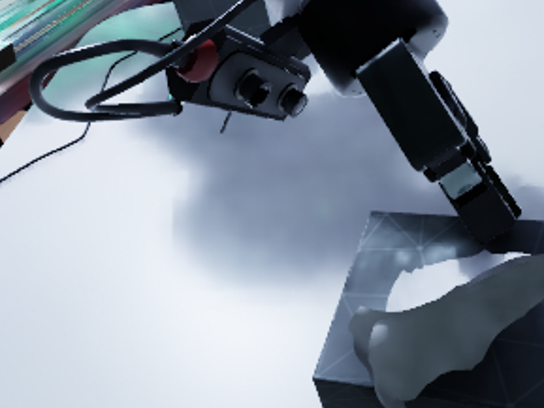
- how far between the tissue at column 418, row 331 and pixel column 61, row 324
No need to be exact.
- Roughly 39 cm
- distance from camera to pixel column 100, row 207? No need to be exact.
- Roughly 63 cm
- Which is the far one, pixel column 61, row 324 or the tissue at column 418, row 331?
- Pixel column 61, row 324
- Depth reading at pixel column 539, row 10? No need to be exact.
- Roughly 72 cm
